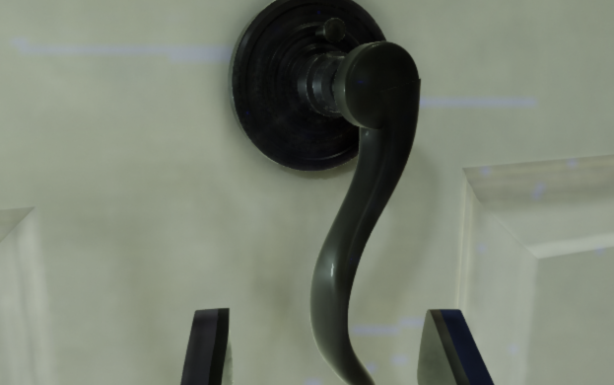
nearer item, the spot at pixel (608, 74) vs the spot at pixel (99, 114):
The spot at pixel (99, 114)
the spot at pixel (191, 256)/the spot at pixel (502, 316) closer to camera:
The spot at pixel (191, 256)
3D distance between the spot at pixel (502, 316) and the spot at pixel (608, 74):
12.5cm
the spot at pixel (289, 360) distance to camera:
23.3cm
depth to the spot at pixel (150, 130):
19.2cm
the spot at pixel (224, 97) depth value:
20.0cm
